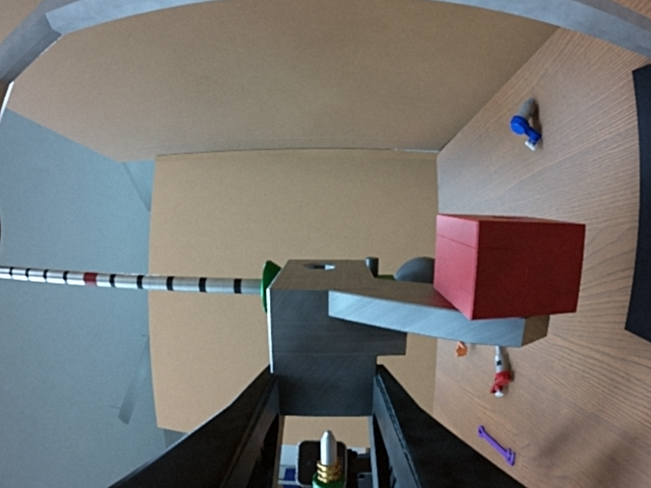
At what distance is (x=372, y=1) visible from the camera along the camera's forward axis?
338 millimetres

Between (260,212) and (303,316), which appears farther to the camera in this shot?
(260,212)

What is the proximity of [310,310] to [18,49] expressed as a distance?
0.619ft

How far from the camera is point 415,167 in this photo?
90.4 centimetres

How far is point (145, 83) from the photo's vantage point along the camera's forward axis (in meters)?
0.52

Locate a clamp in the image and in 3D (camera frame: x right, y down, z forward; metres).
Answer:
[317,357], at (-0.002, 0.027, 0.084)

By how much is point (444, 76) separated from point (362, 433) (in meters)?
0.86

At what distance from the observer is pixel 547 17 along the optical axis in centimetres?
11.6

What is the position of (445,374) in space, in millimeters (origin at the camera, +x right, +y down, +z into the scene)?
(285, 311, 787)

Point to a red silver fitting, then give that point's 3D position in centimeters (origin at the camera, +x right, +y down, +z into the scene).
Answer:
[496,388], at (26.2, 22.3, 48.1)

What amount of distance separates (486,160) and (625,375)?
17.51 inches

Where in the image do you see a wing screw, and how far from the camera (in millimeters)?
(330,484), 166 millimeters

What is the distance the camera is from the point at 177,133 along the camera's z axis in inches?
30.41

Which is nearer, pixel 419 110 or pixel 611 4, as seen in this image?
pixel 611 4

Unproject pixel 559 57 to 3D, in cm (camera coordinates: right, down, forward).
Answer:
(28.2, -22.8, 33.2)

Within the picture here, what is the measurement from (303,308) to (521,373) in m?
0.49

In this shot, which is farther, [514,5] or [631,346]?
[631,346]

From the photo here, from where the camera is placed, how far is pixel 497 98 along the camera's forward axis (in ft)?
1.71

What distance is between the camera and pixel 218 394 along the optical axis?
900 mm

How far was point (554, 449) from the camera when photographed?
0.33 m

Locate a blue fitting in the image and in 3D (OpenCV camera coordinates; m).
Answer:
[518, 125], at (0.245, -0.151, 0.395)
